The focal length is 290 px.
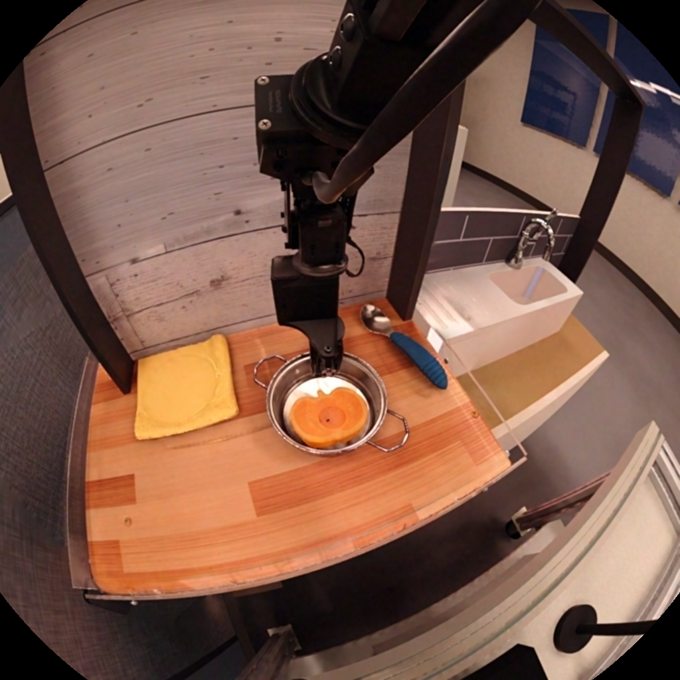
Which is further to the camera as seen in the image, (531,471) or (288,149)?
(531,471)

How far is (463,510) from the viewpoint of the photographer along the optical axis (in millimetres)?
631

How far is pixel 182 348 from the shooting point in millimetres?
290

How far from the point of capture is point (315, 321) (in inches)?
8.65

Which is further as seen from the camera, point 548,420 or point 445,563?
point 548,420

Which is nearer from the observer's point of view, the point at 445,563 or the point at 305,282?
the point at 305,282

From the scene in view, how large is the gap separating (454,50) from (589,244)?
0.65 m

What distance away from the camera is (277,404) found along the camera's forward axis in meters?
0.25

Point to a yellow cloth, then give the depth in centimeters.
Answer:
[192, 392], 25.5 centimeters

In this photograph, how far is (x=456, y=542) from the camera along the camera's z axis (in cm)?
57.3

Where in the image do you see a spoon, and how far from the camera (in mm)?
(419,358), 284 mm

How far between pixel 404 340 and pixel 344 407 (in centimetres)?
11.1

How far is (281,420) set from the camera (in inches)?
9.75

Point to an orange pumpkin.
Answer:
(349, 416)

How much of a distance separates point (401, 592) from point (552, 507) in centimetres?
39.0

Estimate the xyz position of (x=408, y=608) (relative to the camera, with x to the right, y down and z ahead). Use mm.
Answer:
(159, 626, 463)

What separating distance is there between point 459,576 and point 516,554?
200 mm

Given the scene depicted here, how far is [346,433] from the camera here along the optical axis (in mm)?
209

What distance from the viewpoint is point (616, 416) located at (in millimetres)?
796

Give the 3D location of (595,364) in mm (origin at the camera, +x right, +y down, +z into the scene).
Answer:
(486, 47, 405)
